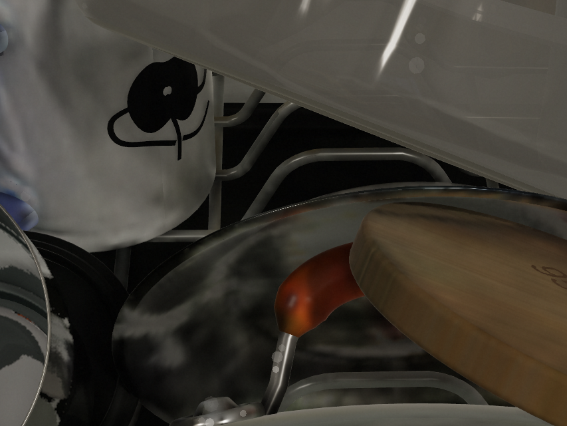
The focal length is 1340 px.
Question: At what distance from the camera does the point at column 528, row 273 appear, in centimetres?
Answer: Its depth is about 26.3 centimetres.

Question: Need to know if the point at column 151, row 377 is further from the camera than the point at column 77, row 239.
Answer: nope

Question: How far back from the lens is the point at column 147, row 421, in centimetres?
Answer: I'd say 43.3 centimetres.

